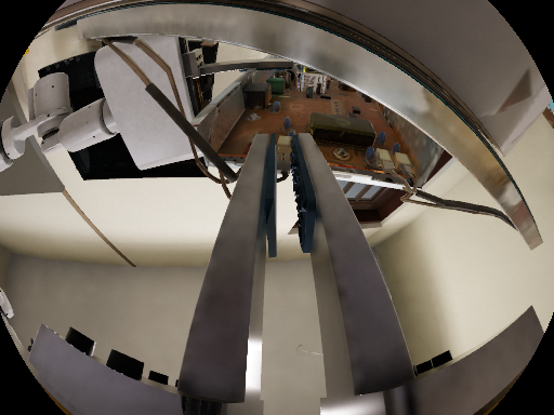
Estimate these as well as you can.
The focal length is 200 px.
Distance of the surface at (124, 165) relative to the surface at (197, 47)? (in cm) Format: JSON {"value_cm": 35.4}
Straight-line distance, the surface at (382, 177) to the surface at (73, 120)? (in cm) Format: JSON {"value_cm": 31.5}
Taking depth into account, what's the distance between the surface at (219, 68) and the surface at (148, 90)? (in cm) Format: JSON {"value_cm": 12.8}
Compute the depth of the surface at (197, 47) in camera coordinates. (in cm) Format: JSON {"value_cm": 24.2}
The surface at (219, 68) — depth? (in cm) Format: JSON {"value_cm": 15.7}
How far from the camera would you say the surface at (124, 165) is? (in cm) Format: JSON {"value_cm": 42.0}
